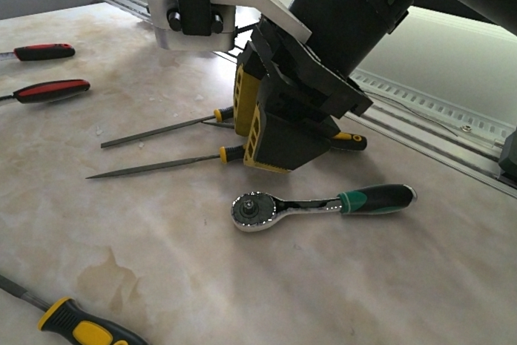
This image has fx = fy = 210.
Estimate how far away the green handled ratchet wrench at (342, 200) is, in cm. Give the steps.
True size ≈ 14.5 cm
Edges: (231, 214), (415, 191)
Size in pixels = √((415 − 231)² + (214 − 191)²) = 185 px
Depth = focal length × true size / size in pixels = 210 × 14.5 / 185 = 16.5 cm
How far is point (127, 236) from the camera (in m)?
0.154
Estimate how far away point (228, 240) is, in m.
0.155
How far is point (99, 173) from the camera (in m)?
0.187
